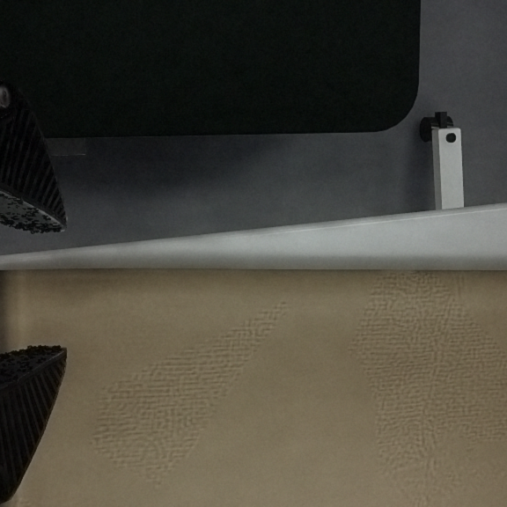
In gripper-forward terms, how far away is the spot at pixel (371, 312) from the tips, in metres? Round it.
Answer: 0.05 metres
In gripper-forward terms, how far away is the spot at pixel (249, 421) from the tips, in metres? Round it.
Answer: 0.04 metres
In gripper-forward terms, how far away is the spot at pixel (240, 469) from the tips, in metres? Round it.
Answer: 0.05 metres
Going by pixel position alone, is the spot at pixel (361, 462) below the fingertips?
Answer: Yes
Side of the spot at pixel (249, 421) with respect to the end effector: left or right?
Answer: Right
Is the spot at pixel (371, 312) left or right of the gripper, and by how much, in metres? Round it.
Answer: 0.10 metres to the right
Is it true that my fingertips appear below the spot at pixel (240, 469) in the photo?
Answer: No
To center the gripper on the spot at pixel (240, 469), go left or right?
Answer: Right
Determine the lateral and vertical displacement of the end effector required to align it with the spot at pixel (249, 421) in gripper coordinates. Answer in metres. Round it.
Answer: 0.05 metres to the right, then 0.05 metres down
